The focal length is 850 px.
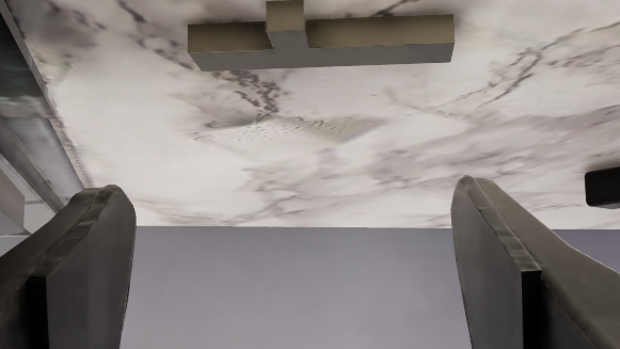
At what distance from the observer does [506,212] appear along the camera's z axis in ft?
0.41

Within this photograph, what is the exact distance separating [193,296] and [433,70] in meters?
0.33

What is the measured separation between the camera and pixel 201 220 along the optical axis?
395 millimetres

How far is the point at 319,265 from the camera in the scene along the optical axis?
1.610ft

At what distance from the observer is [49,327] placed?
0.11m

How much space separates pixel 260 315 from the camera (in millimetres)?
481

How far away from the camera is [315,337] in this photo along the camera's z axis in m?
0.48

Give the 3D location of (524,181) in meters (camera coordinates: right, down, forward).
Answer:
(0.077, 0.003, 0.301)

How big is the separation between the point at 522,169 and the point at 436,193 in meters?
0.05

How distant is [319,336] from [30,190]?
218 mm

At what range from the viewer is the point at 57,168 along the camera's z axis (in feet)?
0.90

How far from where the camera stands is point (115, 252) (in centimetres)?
14.2

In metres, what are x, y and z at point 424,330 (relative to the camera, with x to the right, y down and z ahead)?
(0.067, 0.091, 0.493)

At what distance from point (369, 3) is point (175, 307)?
0.37 m

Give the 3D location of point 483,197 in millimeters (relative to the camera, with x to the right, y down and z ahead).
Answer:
(27, 4, 131)

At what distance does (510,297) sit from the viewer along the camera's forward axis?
0.359ft

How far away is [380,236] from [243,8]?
1.223ft

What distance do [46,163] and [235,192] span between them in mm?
74
